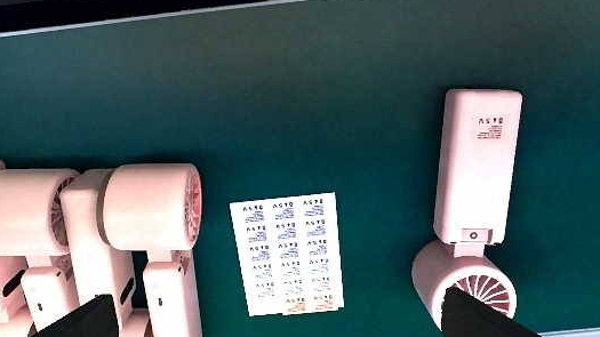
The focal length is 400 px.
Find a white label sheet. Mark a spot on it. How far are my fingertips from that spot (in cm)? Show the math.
Where the fingertips would meet: at (280, 308), depth: about 11.0 cm
White label sheet: at (277, 259), depth: about 33.5 cm
Ahead = object depth - fingertip depth = 33.5 - 11.0 = 22.5 cm
Right of the fingertips: about -0.8 cm
Down from the fingertips: about 5.4 cm
Straight-line distance = sqrt(ahead^2 + right^2 + down^2) = sqrt(22.5^2 + (-0.8)^2 + 5.4^2) = 23.2 cm
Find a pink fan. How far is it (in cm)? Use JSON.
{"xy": [154, 216], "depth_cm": 25.4}
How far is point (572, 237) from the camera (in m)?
0.334
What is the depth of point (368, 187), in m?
0.316
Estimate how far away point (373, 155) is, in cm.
30.6
